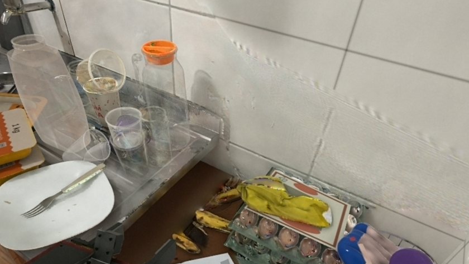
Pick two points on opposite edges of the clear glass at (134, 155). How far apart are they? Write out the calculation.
Actual span ~ 6.1 cm
Edges: (118, 158), (146, 154)
Apparent span = sqrt((146 - 118)**2 + (158 - 154)**2) = 28 px
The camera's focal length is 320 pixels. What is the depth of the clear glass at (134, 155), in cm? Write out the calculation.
Depth = focal length * actual span / apparent span = 320 * 6.1 / 28 = 69.7 cm
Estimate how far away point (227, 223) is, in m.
0.77
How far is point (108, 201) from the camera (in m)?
0.65
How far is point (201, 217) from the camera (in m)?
0.78
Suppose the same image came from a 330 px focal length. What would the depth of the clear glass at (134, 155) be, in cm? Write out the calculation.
Depth = focal length * actual span / apparent span = 330 * 6.1 / 28 = 71.9 cm
